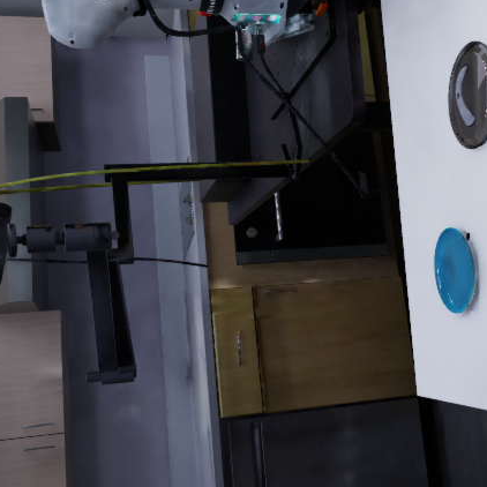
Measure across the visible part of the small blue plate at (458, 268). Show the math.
True size ≈ 9.8 cm
Edges: (450, 227), (459, 312)
Apparent size = √((459 - 450)² + (312 - 227)²) = 85 px
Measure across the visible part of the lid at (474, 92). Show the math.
True size ≈ 11.2 cm
Edges: (474, 41), (474, 148)
Apparent size = 148 - 41 = 107 px
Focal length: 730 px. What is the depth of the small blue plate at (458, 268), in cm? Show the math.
Distance = focal length · true size / apparent size = 730 · 9.8 / 85 = 84.2 cm
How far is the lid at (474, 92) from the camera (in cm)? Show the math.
Distance = focal length · true size / apparent size = 730 · 11.2 / 107 = 76.4 cm
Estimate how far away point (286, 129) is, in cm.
144.9
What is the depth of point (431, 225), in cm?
90.7
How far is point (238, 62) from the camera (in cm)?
183.0
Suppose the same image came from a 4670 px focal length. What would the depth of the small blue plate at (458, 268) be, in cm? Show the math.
Distance = focal length · true size / apparent size = 4670 · 9.8 / 85 = 538.4 cm
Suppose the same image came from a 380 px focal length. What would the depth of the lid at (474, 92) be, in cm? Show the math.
Distance = focal length · true size / apparent size = 380 · 11.2 / 107 = 39.8 cm
